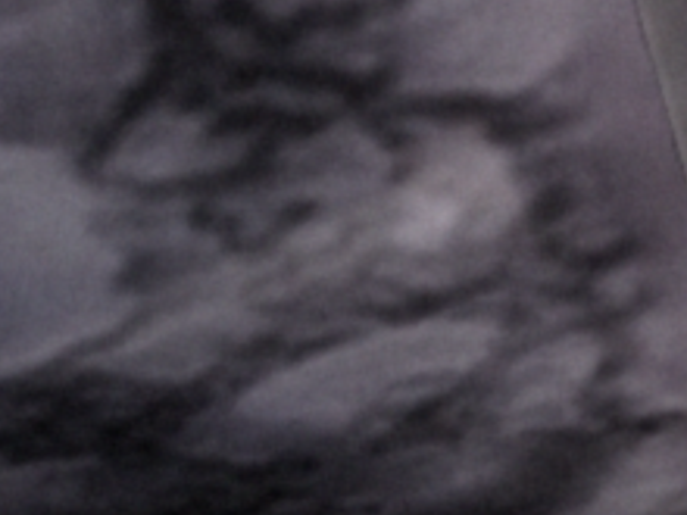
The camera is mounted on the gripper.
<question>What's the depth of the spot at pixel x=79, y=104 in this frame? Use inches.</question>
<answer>Roughly 4.0 in.</answer>
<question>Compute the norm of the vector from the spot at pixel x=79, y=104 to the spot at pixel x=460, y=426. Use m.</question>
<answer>About 0.043 m apart.</answer>
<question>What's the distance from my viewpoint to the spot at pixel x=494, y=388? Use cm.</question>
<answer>12.2 cm from the camera.</answer>
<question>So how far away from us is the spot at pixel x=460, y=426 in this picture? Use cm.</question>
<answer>Roughly 12.3 cm.</answer>
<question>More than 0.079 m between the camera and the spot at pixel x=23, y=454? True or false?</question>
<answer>true</answer>
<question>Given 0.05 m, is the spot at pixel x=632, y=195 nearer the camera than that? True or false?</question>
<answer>false</answer>
